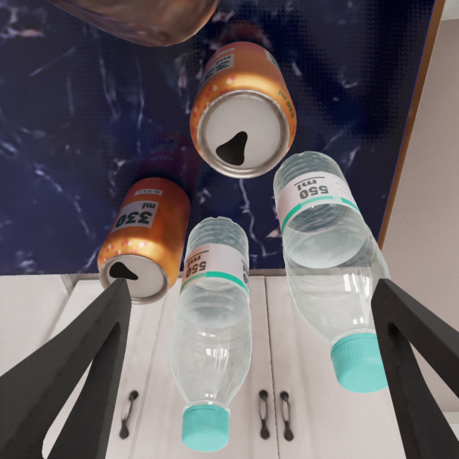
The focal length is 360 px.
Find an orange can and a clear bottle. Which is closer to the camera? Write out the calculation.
Orange can: at (238, 93), depth ≈ 20.4 cm
Clear bottle: at (202, 330), depth ≈ 26.2 cm
Compare the depths: 20.4 < 26.2
Closer to the camera: orange can
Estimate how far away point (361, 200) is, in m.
0.37
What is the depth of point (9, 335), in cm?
115.2
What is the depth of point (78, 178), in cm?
36.4
